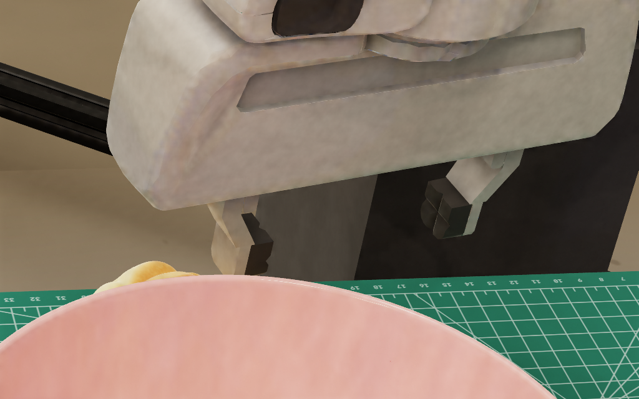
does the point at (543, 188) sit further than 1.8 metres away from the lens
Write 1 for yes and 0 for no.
0
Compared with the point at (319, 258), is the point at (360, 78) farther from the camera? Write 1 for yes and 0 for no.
0
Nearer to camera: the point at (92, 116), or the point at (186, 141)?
point at (186, 141)
